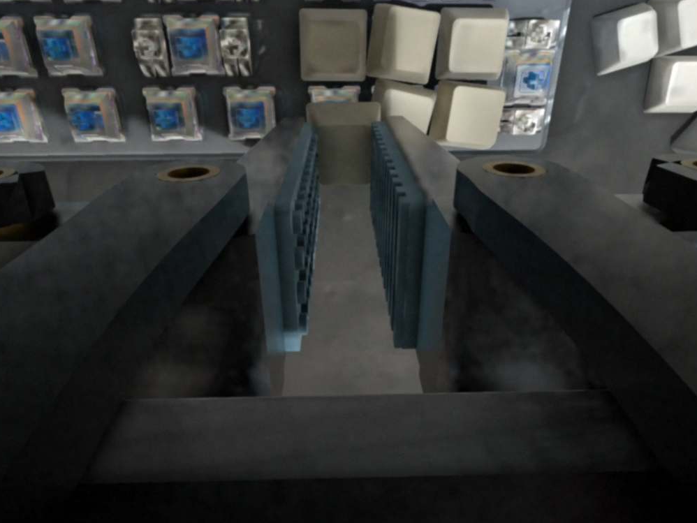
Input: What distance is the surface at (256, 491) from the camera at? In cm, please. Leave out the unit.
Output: 1.9
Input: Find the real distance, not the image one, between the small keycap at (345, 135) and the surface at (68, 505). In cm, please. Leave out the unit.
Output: 9.8
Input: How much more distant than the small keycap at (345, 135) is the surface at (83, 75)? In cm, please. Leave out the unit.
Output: 3.1
